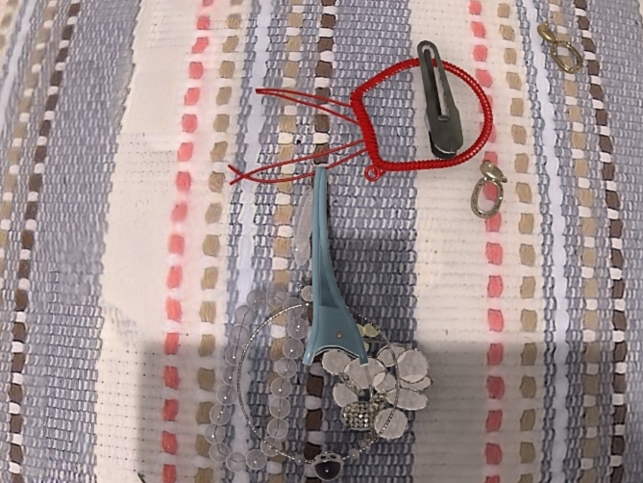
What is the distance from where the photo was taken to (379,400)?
0.183 m

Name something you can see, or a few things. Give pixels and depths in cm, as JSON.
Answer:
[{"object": "silver chain", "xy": [333, 463], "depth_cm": 17.3}, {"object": "blue hair clip", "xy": [341, 331], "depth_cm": 17.6}, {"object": "flower-shaped brooch", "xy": [358, 373], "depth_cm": 18.7}, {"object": "metallic hair clip", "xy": [445, 132], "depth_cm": 19.9}, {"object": "translucent bead bracelet", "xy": [240, 335], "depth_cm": 19.0}, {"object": "red string bracelet", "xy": [485, 132], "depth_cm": 21.0}]

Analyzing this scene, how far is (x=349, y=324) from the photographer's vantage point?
17.8 centimetres

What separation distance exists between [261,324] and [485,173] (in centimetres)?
10.6

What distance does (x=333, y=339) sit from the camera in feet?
0.578

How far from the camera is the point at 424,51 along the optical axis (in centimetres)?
21.7

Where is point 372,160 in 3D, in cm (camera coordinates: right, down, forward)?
(2.0, -3.2, 20.9)

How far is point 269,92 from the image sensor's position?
0.216 meters

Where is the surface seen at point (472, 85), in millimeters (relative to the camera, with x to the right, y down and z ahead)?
(64, -67, 215)

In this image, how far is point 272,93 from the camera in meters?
0.216

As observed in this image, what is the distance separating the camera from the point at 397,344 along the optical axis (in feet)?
0.619

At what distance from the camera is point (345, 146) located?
0.688 ft
